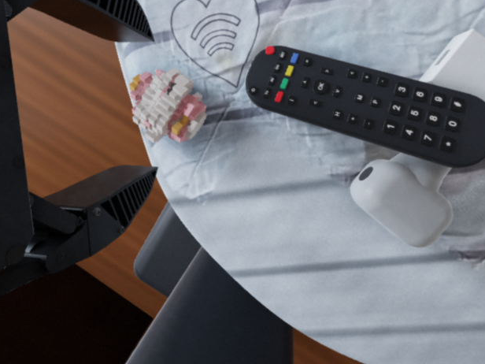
is the black remote control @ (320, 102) on the gripper's right side
Reply YES or NO.
=> YES.
is pixel (400, 77) on the gripper's right side
Reply YES or NO.
=> YES.
distance camera the black remote control
[centimeters] Leave out the unit.
=> 16.8
How far is pixel (400, 77) beyond where the jaws currently end, along the gripper axis in centimeters? Leave out the unit.
=> 1.3
How far do the arm's fingertips sit from pixel (183, 294) in centimeters? Leave out the unit.
=> 25.2
